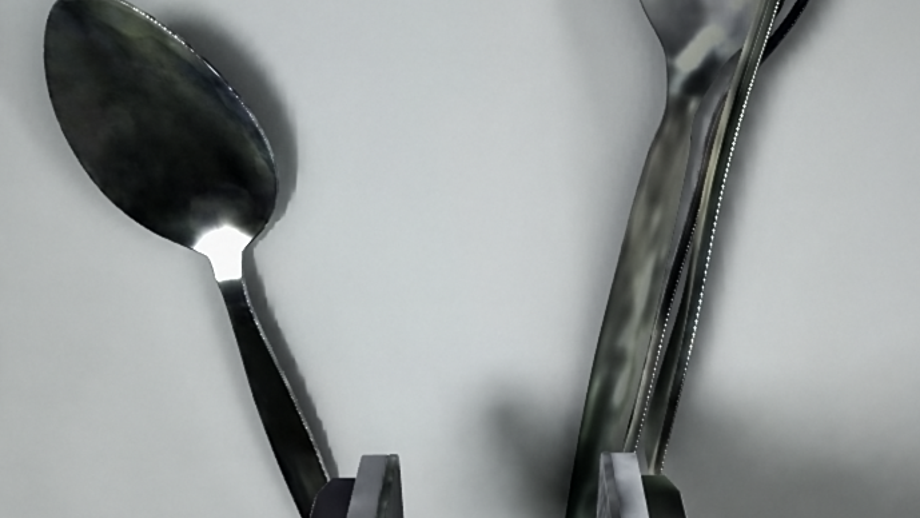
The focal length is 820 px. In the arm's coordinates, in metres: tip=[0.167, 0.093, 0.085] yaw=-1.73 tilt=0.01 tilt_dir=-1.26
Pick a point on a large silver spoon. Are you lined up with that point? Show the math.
Large silver spoon: pixel (154, 170)
Where the gripper would land: (502, 354)
Error right in the image ≈ -0.073 m
Error up in the image ≈ 0.047 m
Image right, in the arm's axes = (cos(yaw), sin(yaw)) = (cos(-1.73), sin(-1.73)) = (-0.159, -0.987)
Image up, in the arm's axes = (-sin(yaw), cos(yaw)) = (0.987, -0.159)
Move = error right · image right + error up · image up = -0.073 · (-0.159, -0.987) + 0.047 · (0.987, -0.159) = (0.058, 0.065) m
Target = tip + move = (0.167, 0.093) + (0.058, 0.065) = (0.225, 0.158) m
Length of the move = √(0.058² + 0.065²) = 0.087 m
Lined up (within 0.02 m)? 0.087 ≥ 0.02, so no
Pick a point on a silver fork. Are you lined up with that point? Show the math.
Silver fork: pixel (705, 11)
Where the gripper would land: (502, 354)
Error right in the image ≈ 0.037 m
Error up in the image ≈ 0.080 m
Image right, in the arm's axes = (cos(yaw), sin(yaw)) = (cos(-1.73), sin(-1.73)) = (-0.159, -0.987)
Image up, in the arm's axes = (-sin(yaw), cos(yaw)) = (0.987, -0.159)
Move = error right · image right + error up · image up = 0.037 · (-0.159, -0.987) + 0.080 · (0.987, -0.159) = (0.073, -0.049) m
Target = tip + move = (0.167, 0.093) + (0.073, -0.049) = (0.240, 0.044) m
Length of the move = √(0.073² + (-0.049)²) = 0.088 m
Lined up (within 0.02 m)? 0.088 ≥ 0.02, so no
